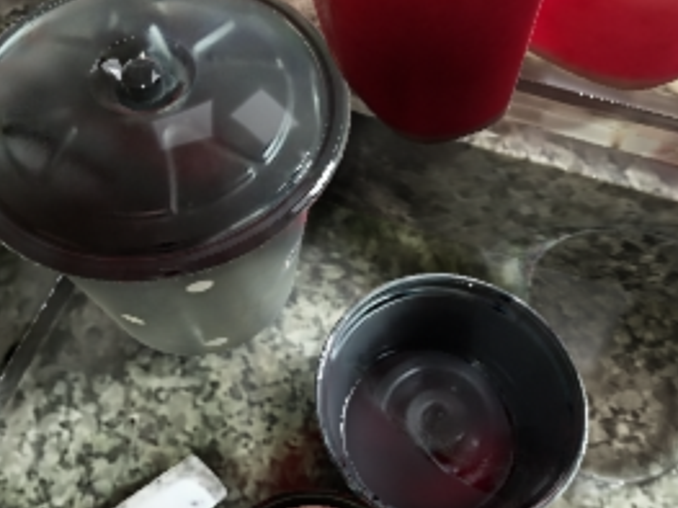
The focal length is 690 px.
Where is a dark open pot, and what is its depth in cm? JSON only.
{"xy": [449, 359], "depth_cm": 43.4}
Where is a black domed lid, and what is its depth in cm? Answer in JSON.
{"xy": [70, 135], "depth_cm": 30.0}
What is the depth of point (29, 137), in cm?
30.5
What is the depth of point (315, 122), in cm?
31.8
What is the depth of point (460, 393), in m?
0.425
